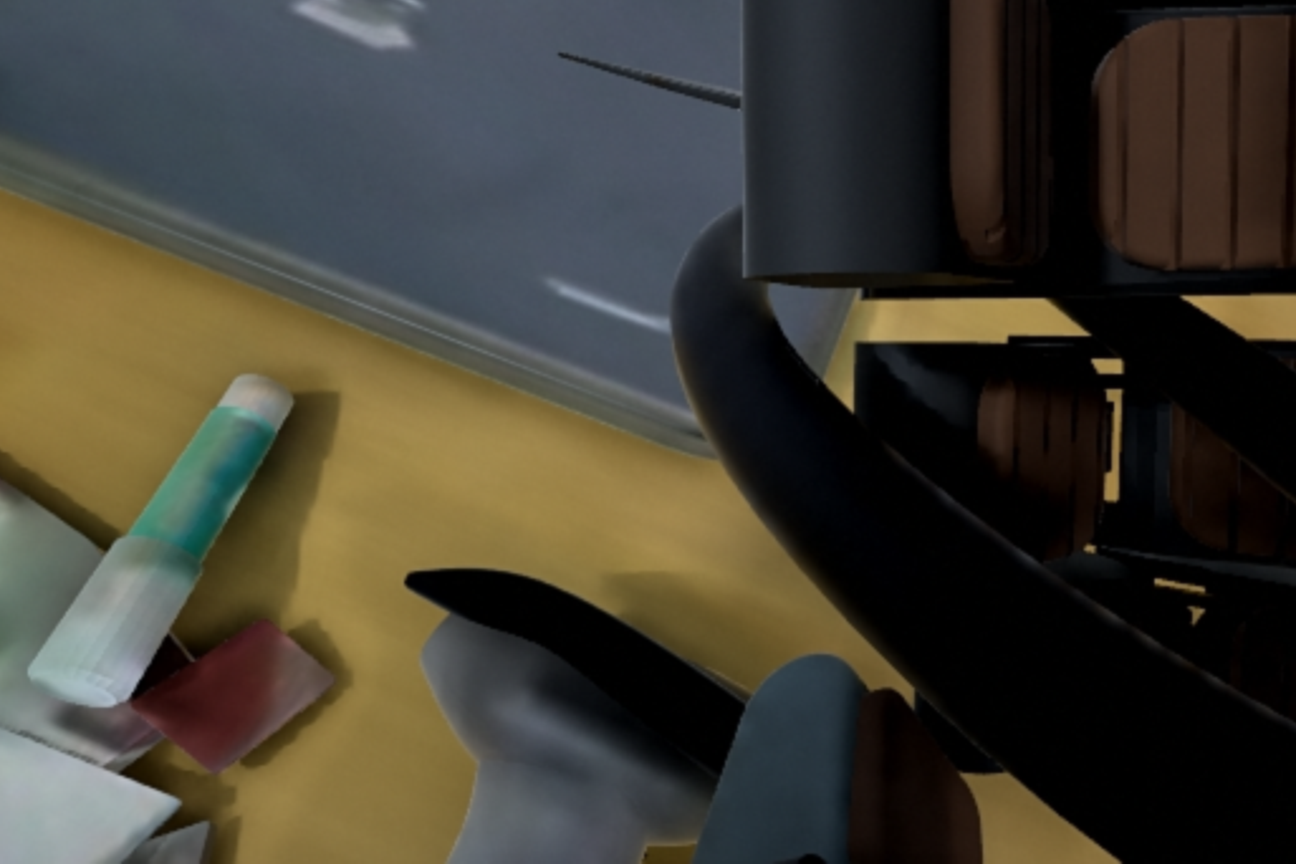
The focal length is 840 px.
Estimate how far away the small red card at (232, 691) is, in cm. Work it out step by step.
Physical size: about 2.9 cm
Opposite edges: (203, 654), (267, 737)
Size in pixels = sqrt((267 - 203)^2 + (737 - 654)^2) = 105 px
Depth = focal length * physical size / size in pixels = 840 * 2.9 / 105 = 23.2 cm
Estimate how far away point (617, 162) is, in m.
0.355
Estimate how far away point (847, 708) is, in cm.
7.5
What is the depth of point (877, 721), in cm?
7.3
